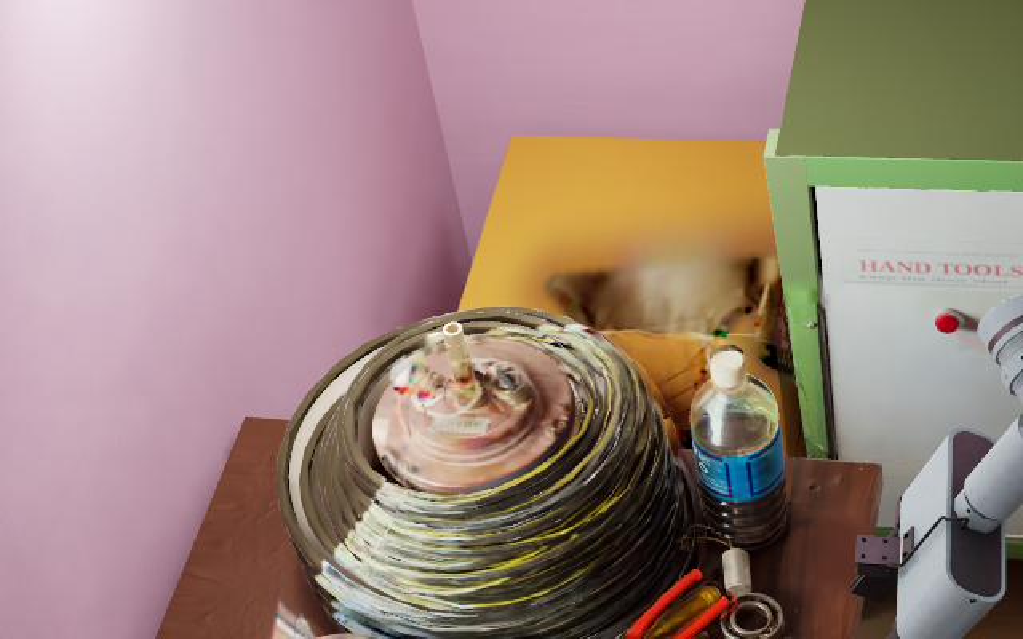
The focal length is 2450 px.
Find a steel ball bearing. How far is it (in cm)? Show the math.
Location: (764, 603)
Opposite edges: (721, 615), (782, 615)
Span in the image = 782 - 721 = 61 px
True span: about 5.6 cm
Distance from the camera = focal length * true span / span in the image = 2450 * 5.6 / 61 = 224.9 cm
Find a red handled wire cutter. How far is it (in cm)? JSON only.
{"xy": [646, 619], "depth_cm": 223.3}
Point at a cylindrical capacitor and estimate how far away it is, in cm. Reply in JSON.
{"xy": [734, 577], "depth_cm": 225.0}
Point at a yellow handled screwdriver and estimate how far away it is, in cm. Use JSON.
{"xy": [691, 603], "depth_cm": 223.8}
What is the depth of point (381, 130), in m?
2.944
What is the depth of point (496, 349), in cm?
225.4
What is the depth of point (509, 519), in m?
2.115
